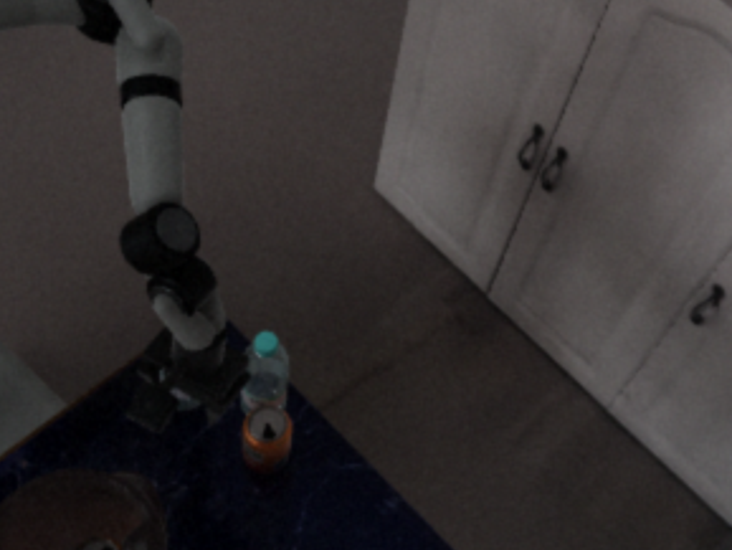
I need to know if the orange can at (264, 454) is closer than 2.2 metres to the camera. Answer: Yes.
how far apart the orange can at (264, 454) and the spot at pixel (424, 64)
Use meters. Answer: 1.07 metres.
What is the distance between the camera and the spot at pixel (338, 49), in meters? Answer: 2.99 metres.
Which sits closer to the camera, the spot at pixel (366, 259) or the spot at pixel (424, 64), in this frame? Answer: The spot at pixel (424, 64).
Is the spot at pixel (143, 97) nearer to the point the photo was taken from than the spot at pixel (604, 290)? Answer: Yes.
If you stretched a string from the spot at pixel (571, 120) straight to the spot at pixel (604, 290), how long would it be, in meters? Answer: 0.41 metres.
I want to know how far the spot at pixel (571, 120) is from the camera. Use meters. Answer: 2.03 metres.
